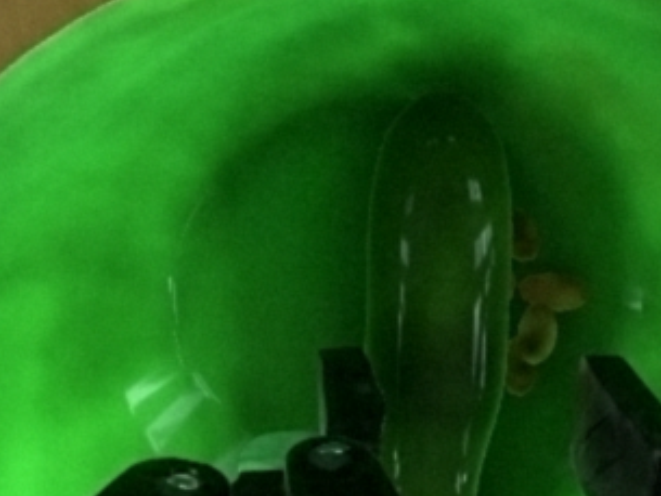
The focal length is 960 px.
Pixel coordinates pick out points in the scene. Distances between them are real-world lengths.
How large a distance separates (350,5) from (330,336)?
82mm

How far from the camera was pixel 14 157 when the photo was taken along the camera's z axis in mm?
119

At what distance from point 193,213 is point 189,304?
0.066 feet

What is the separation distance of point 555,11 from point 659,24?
15 millimetres

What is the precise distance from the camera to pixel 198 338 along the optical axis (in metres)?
0.193

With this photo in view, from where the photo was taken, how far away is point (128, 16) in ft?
0.320

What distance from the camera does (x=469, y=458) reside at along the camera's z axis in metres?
0.176

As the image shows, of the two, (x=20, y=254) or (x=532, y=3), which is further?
(x=20, y=254)

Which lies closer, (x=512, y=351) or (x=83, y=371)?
(x=83, y=371)

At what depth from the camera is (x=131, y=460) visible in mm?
184

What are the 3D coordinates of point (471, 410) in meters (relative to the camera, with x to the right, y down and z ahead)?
(0.025, 0.029, 0.170)

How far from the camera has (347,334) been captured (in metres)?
0.195

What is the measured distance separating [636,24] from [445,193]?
0.146ft

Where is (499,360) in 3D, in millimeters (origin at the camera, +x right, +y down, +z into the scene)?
(30, 20, 169)

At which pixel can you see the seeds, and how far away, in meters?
(542, 286), 0.187 meters

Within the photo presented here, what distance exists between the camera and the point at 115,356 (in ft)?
0.590

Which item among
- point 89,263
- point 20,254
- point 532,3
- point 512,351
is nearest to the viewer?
point 532,3

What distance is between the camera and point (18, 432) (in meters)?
0.160
